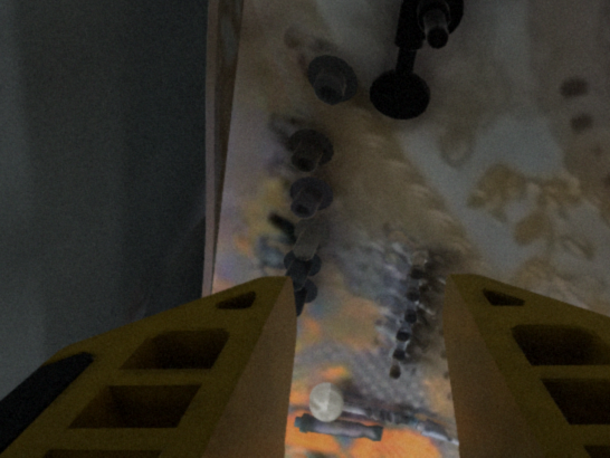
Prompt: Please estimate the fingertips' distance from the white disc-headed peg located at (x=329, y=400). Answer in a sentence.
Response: From the end effector fingertips to the white disc-headed peg located at (x=329, y=400) it is 15.6 cm.

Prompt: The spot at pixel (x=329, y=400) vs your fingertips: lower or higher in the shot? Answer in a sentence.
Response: The spot at pixel (x=329, y=400) is lower in the shot.

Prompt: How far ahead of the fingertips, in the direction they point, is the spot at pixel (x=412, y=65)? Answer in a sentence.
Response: The fingertips would draw even with the spot at pixel (x=412, y=65) after a forward move of 9.2 cm.

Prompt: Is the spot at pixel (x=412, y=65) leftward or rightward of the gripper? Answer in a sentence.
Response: Measured against the claw, the spot at pixel (x=412, y=65) lies right.

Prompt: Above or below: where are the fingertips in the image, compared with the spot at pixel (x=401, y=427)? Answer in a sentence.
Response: The fingertips appear above the spot at pixel (x=401, y=427) in the image.

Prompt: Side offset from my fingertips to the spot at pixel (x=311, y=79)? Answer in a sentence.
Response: The arm's lateral step to align the jaws with the spot at pixel (x=311, y=79) is 1.8 cm to the left.

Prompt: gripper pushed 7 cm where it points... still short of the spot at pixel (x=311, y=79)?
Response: Yes

